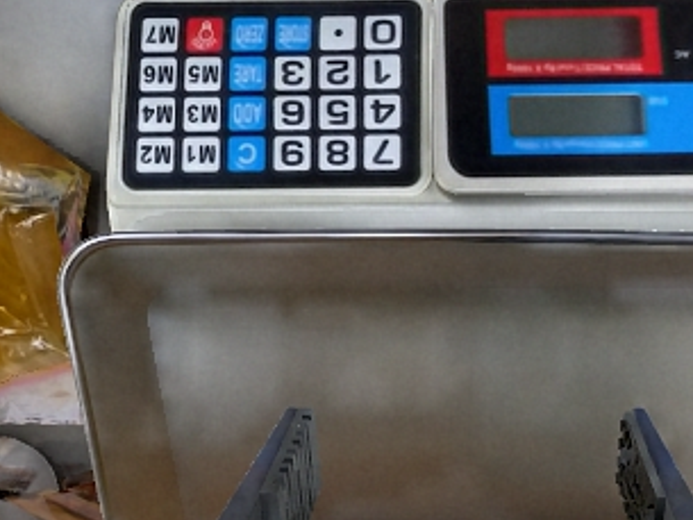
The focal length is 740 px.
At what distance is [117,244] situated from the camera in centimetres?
27.5

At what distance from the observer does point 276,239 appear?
0.871 feet

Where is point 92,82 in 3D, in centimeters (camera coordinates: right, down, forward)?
(-11.8, -8.2, 39.1)

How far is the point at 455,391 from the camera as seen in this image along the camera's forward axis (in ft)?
0.964

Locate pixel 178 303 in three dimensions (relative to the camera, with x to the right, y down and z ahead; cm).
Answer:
(-6.3, 1.8, 29.9)

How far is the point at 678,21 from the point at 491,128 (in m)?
0.090

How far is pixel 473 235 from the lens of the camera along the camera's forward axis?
9.97 inches

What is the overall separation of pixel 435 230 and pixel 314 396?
0.304 feet

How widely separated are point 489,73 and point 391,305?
102mm

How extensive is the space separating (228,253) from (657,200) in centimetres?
16.8

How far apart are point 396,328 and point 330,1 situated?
141 millimetres

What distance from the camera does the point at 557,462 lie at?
11.66 inches

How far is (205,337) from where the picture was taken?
11.93 inches

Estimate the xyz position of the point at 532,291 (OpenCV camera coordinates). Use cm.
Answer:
(7.1, 1.2, 27.3)

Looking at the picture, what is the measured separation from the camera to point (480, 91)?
0.300m

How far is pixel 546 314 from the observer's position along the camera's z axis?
10.91 inches

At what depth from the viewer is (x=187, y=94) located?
32.8 cm
